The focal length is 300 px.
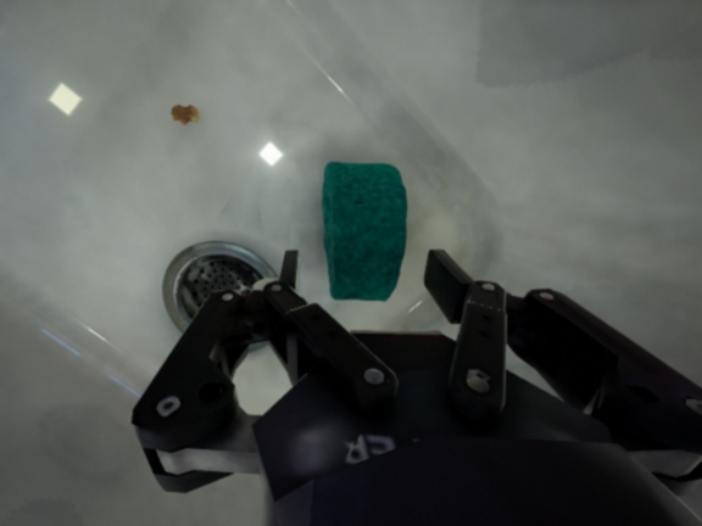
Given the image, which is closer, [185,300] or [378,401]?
[378,401]

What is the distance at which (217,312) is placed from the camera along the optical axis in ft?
0.32

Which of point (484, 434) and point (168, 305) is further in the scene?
point (168, 305)

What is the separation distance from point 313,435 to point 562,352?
0.10 meters

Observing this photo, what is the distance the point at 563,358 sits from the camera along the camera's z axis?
123 mm

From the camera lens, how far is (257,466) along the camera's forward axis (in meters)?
0.07

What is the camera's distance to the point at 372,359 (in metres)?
0.08

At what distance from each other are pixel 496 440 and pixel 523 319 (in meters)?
0.09

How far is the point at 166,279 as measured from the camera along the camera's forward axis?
24.5cm

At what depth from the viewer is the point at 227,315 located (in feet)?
0.32

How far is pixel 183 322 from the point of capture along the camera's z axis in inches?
10.21

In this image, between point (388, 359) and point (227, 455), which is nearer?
point (227, 455)

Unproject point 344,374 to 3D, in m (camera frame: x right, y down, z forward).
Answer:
(-0.003, 0.028, 0.075)

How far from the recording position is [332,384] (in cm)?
8.0

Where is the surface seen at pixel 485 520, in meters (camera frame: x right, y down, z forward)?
(0.013, 0.027, 0.033)

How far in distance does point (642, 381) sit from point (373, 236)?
0.11m

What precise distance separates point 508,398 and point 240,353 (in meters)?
0.09
